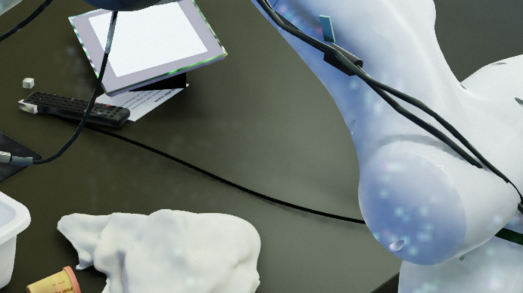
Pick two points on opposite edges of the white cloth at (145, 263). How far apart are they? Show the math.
Actual size ≈ 23.1 cm
Edge pixels: (78, 259), (258, 272)
Size in the image = sqrt((258 - 78)^2 + (272 - 259)^2) = 180 px
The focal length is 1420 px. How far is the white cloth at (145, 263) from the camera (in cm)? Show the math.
Distance from the camera = focal length * actual size / size in the image = 1420 * 23.1 / 180 = 182.2 cm
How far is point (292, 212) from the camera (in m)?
1.965
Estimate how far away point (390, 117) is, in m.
1.063
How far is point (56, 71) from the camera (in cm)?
232.7
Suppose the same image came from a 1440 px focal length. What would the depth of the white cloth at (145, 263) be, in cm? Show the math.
Distance from the camera = focal length * actual size / size in the image = 1440 * 23.1 / 180 = 184.8 cm
